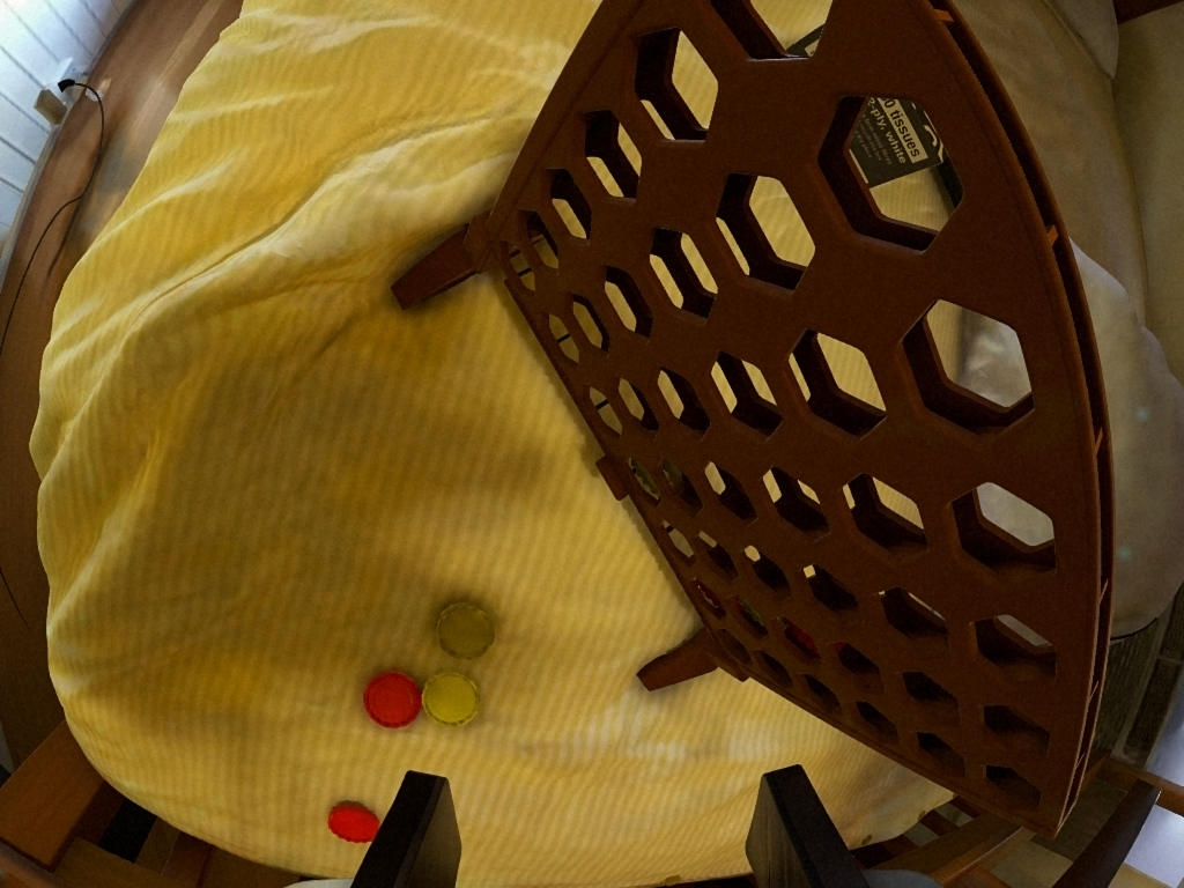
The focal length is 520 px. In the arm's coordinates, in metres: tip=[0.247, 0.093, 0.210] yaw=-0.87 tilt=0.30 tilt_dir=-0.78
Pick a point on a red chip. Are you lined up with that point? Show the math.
Red chip: at (393, 707)
Where the gripper would land: (484, 540)
Error right in the picture ~ -0.057 m
Error up in the picture ~ -0.088 m
Picture right, in the arm's axes = (cos(yaw), sin(yaw)) = (cos(-0.87), sin(-0.87)) = (0.645, -0.764)
Picture up, in the arm's axes = (-sin(yaw), cos(yaw)) = (0.764, 0.645)
Move = error right * picture right + error up * picture up = -0.057 * (0.645, -0.764) + (-0.088) * (0.764, 0.645) = (-0.104, -0.013) m
New position = tip + move = (0.247, 0.093) + (-0.104, -0.013) = (0.143, 0.080) m
Distance to move = sqrt((-0.104)**2 + (-0.013)**2) = 0.105 m
Lined up (within 0.02 m)? 0.105 >= 0.02, so no
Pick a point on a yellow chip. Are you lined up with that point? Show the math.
Yellow chip: at (476, 635)
Where the gripper would land: (484, 540)
Error right in the picture ~ -0.008 m
Error up in the picture ~ -0.052 m
Picture right, in the arm's axes = (cos(yaw), sin(yaw)) = (cos(-0.87), sin(-0.87)) = (0.645, -0.764)
Picture up, in the arm's axes = (-sin(yaw), cos(yaw)) = (0.764, 0.645)
Move = error right * picture right + error up * picture up = -0.008 * (0.645, -0.764) + (-0.052) * (0.764, 0.645) = (-0.045, -0.027) m
New position = tip + move = (0.247, 0.093) + (-0.045, -0.027) = (0.202, 0.066) m
Distance to move = sqrt((-0.045)**2 + (-0.027)**2) = 0.052 m
Lined up (within 0.02 m)? 0.052 >= 0.02, so no
